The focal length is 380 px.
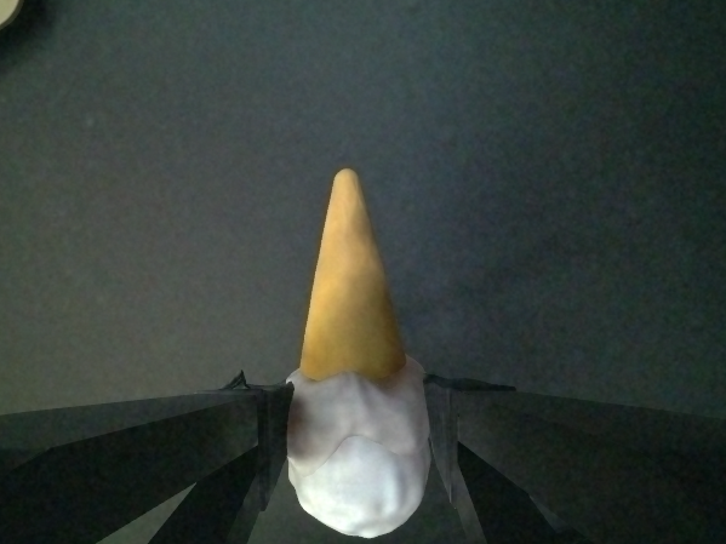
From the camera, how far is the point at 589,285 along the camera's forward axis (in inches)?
6.63

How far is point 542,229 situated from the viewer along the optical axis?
16.5 centimetres

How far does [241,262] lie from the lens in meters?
0.17

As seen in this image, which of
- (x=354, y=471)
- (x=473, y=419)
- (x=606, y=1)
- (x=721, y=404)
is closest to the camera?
(x=473, y=419)

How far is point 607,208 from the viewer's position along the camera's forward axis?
163mm

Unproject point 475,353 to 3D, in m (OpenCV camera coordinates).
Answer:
(0.052, 0.037, 0.174)

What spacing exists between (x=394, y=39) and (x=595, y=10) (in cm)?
8.1

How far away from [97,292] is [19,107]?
8.2 cm

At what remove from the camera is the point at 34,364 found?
0.581 ft

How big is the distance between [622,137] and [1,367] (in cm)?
29.3

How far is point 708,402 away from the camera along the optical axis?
0.18 m

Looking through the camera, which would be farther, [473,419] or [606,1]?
[606,1]

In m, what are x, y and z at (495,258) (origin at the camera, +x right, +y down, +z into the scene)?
(0.058, -0.006, 0.167)

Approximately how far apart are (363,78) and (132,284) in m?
0.13

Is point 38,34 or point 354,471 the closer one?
point 354,471

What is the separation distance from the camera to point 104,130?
0.16 meters

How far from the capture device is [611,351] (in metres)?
0.17

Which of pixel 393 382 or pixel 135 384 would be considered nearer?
pixel 393 382

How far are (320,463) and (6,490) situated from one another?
0.07m

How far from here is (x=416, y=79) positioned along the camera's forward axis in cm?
15.5

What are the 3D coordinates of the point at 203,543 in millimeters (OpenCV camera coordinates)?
(-25, 43, 61)

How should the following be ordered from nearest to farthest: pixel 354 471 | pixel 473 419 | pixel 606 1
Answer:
pixel 473 419 → pixel 354 471 → pixel 606 1

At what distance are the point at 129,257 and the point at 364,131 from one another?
116 mm
